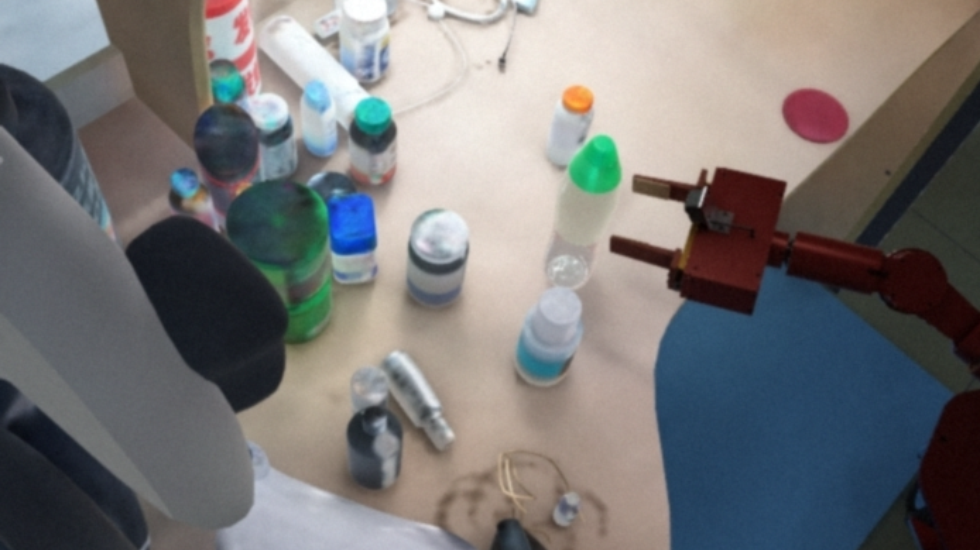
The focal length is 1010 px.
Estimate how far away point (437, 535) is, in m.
0.92
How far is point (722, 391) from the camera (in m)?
1.95
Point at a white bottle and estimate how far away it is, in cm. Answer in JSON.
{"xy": [566, 133], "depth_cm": 117.2}
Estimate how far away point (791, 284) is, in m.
2.10
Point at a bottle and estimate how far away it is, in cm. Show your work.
Pixel: (585, 219)
Edge pixels: (555, 213), (607, 228)
Size in the image = √((607 - 555)² + (228 - 213)²) = 54 px
True size ≈ 5.6 cm
Distance from the camera = focal length · true size / size in the image = 1010 · 5.6 / 54 = 104.7 cm
